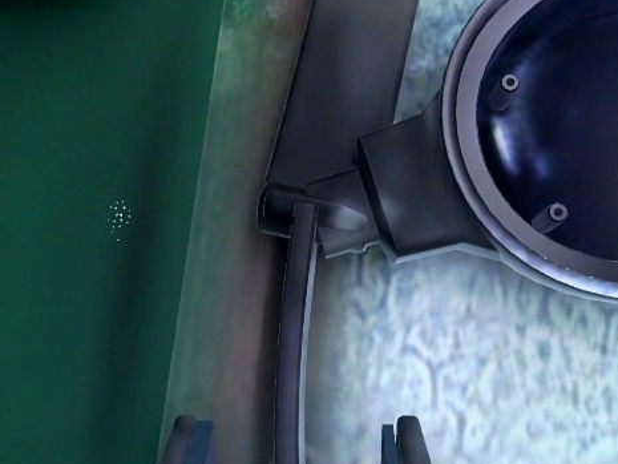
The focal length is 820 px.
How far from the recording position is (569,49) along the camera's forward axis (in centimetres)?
19.7

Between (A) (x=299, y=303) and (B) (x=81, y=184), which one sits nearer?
(A) (x=299, y=303)

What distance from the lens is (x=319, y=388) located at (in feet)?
0.628

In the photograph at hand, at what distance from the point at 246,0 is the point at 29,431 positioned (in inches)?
4.60

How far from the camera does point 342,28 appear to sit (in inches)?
7.73

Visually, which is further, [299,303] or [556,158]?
[556,158]

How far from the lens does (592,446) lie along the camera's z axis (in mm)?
188

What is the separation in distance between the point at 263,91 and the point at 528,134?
0.214 ft

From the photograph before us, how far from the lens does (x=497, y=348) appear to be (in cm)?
19.2

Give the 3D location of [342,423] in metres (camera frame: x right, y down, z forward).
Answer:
(0.008, 0.044, 0.190)

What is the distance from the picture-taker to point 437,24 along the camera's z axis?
0.207 m

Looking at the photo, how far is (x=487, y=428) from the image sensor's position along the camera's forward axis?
7.45 inches

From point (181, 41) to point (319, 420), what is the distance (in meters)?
0.100

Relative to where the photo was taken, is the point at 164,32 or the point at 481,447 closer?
the point at 481,447

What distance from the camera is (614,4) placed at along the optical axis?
0.196 meters

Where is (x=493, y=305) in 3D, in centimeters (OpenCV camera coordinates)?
(4.4, 1.7, 19.4)

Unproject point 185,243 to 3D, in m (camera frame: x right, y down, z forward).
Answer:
(-0.030, 0.003, 0.199)

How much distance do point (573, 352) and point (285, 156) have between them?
8.1 centimetres

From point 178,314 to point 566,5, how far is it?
0.117 m

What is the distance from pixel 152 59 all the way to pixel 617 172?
11.8 centimetres

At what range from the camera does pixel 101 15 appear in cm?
21.0
